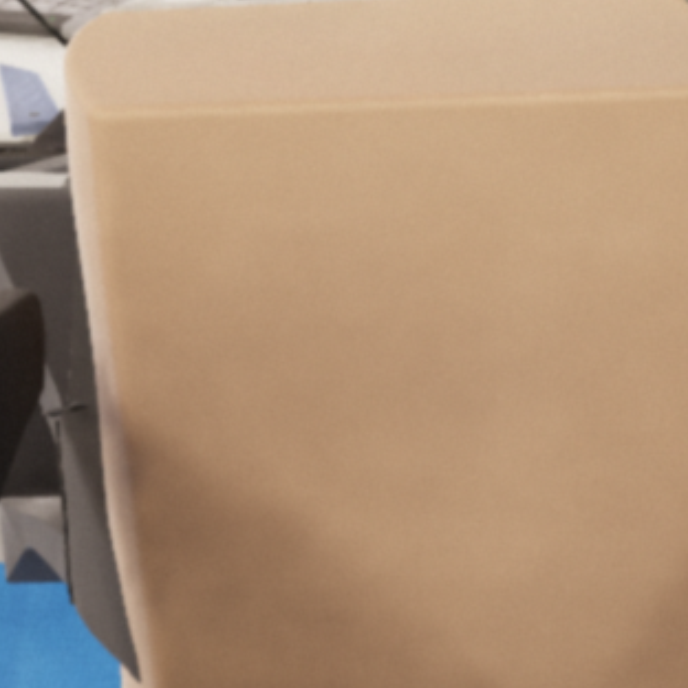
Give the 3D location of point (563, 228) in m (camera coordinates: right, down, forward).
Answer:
(0.019, -0.010, 0.139)

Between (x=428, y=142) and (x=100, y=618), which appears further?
(x=100, y=618)

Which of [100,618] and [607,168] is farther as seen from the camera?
[100,618]

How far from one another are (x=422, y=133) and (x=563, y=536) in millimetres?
43

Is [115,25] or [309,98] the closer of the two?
[309,98]

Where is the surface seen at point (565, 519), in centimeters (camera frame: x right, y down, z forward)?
(2.1, 1.6, 15.4)

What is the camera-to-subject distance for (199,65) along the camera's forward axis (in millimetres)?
144

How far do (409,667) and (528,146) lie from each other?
5.7 cm

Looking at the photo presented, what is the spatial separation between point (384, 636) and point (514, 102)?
0.057 m

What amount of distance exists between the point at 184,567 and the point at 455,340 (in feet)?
0.117

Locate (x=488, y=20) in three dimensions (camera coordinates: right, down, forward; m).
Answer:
(0.014, -0.031, 0.153)

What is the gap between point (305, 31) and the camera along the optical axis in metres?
0.152

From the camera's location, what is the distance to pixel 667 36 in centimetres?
14.7

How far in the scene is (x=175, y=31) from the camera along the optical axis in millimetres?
154

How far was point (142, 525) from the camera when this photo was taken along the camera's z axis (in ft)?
0.510

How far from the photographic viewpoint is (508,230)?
13.9cm

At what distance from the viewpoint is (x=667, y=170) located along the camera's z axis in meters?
0.136

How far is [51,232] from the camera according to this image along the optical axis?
0.219 metres

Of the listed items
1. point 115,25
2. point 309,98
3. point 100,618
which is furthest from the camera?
point 100,618

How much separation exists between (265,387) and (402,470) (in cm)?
1.5

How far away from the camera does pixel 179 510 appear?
0.506 feet

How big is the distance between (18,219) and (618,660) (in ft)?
0.344

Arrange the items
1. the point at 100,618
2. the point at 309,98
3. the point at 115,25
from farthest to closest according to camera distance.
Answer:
the point at 100,618 → the point at 115,25 → the point at 309,98
